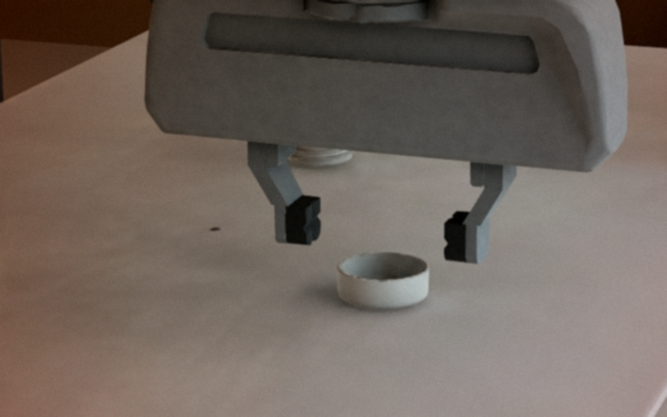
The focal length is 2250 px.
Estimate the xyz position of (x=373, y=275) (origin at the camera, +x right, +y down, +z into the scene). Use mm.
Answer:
(17, 29, 967)

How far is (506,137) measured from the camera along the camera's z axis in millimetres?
893

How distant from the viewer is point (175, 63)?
93.6cm

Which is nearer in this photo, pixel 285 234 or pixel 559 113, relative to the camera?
pixel 559 113

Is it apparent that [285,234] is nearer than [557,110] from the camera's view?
No

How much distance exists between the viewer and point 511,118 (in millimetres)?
890

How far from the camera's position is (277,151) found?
3.082 feet

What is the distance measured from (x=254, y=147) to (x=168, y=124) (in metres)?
0.038

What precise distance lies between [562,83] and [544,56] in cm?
1.3

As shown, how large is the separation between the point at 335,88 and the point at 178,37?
7.1cm

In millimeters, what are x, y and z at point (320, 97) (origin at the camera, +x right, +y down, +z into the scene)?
(-5, -45, 917)

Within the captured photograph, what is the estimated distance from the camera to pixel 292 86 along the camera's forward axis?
3.018 feet

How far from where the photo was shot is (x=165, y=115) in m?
0.944

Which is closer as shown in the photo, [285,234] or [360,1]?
[360,1]

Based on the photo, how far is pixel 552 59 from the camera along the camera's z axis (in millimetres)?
876

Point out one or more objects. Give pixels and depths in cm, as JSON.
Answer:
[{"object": "white bottle cap", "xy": [388, 289], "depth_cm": 93.0}]

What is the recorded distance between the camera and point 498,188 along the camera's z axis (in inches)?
35.80

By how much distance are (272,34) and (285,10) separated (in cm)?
1.3
